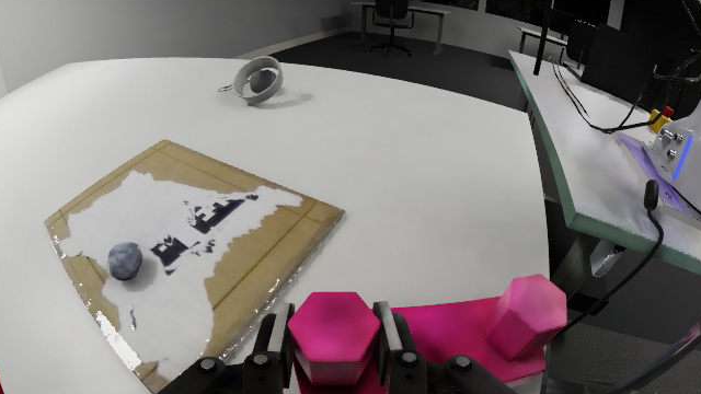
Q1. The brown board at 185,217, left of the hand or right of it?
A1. left

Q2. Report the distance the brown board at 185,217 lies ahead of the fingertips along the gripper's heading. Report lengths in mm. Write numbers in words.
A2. one hundred nineteen millimetres

